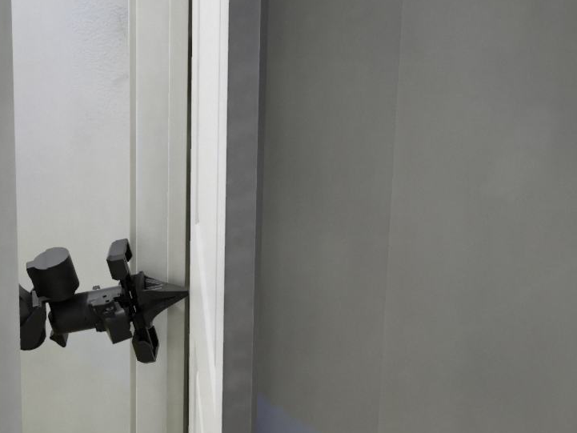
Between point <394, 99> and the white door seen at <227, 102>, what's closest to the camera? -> white door seen at <227, 102>
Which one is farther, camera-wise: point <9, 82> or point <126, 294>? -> point <126, 294>
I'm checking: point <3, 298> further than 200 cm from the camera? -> Yes.
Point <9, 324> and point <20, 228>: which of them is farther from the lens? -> point <20, 228>
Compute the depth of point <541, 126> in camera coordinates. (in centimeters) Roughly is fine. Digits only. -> 374
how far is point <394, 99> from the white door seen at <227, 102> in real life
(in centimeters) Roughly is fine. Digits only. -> 111
